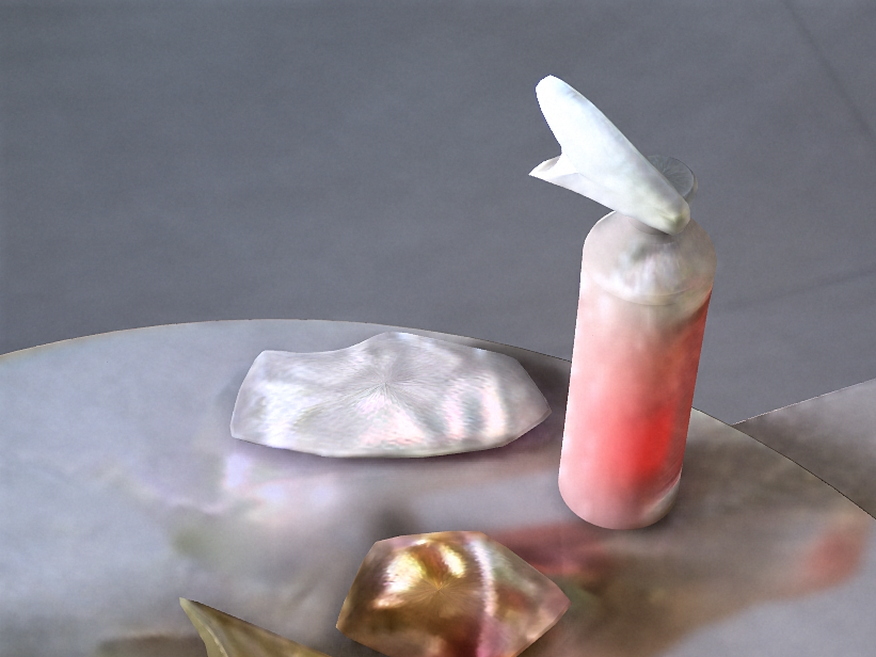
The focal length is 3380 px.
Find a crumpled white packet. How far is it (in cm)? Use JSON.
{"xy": [392, 397], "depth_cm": 146.7}
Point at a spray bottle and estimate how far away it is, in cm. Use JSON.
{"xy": [634, 448], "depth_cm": 140.2}
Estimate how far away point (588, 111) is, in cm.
132.0
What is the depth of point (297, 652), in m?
1.373
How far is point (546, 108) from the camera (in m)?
1.331
